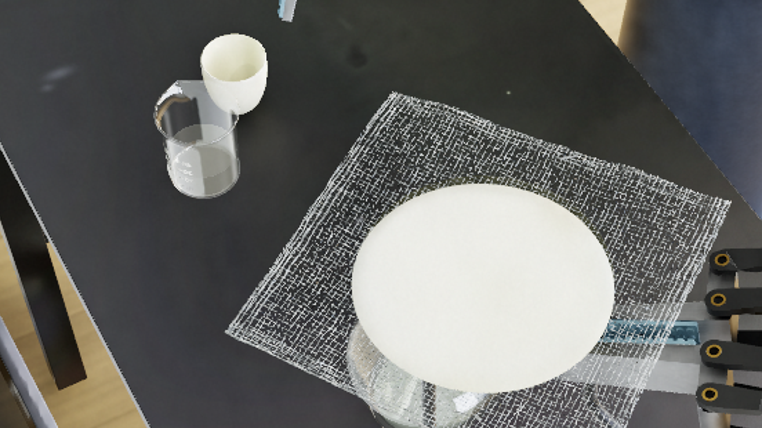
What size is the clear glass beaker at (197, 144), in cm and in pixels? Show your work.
Real size ≈ 7.5 cm
Edges: (197, 80), (197, 198)
Size in pixels = 198 − 80 = 118 px
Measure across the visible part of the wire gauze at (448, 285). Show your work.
Real size ≈ 10.2 cm
Edges: (352, 281), (614, 294)
Size in pixels = √((614 − 352)² + (294 − 281)²) = 262 px
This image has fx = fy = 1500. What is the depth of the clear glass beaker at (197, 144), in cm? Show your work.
Distance from the camera = focal length × real size ÷ size in pixels = 1500 × 7.5 ÷ 118 = 95.3 cm
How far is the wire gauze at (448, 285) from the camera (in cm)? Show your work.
Distance from the camera = focal length × real size ÷ size in pixels = 1500 × 10.2 ÷ 262 = 58.4 cm
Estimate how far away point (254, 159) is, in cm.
97.3
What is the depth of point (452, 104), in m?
1.001
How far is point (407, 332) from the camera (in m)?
0.574
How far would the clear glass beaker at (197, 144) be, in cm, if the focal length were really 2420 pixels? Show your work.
Distance from the camera = focal length × real size ÷ size in pixels = 2420 × 7.5 ÷ 118 = 153.8 cm
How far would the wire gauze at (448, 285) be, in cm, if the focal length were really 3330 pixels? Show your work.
Distance from the camera = focal length × real size ÷ size in pixels = 3330 × 10.2 ÷ 262 = 129.6 cm
